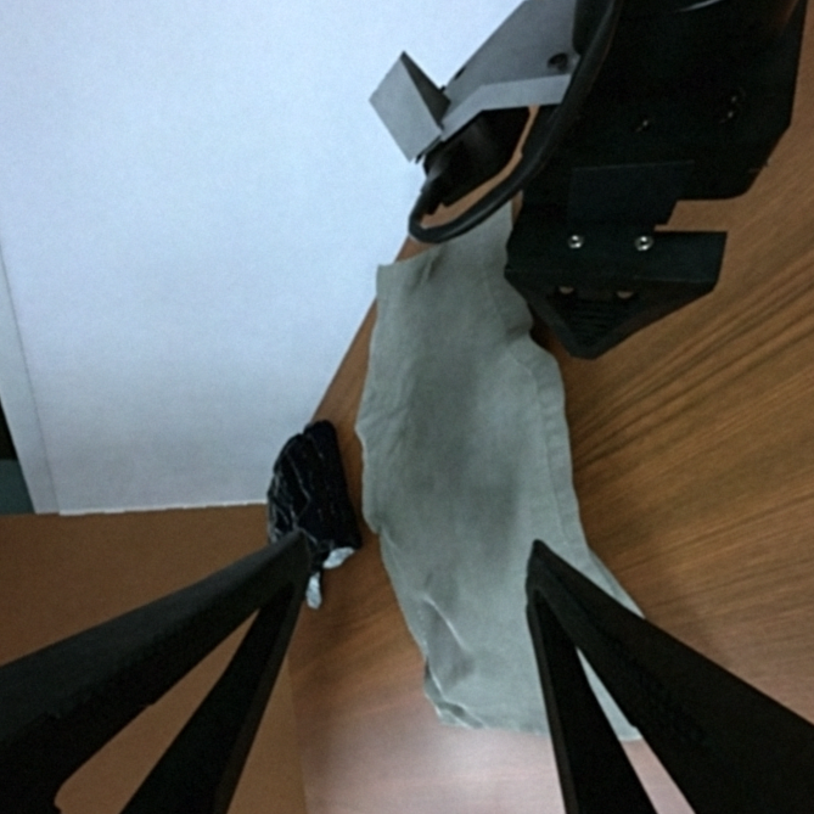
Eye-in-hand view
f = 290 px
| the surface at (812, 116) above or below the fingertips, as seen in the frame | Above. |
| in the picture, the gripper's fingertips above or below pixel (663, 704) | Above. |
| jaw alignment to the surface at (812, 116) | 0.205 m right, then 0.165 m up. |
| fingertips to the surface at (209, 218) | 0.449 m. |
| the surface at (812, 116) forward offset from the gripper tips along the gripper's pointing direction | 0.152 m. |
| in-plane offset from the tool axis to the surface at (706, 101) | 0.078 m right, then 0.122 m up. |
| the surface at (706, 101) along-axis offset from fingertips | 0.041 m. |
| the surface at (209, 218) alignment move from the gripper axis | 0.258 m left, then 0.164 m up. |
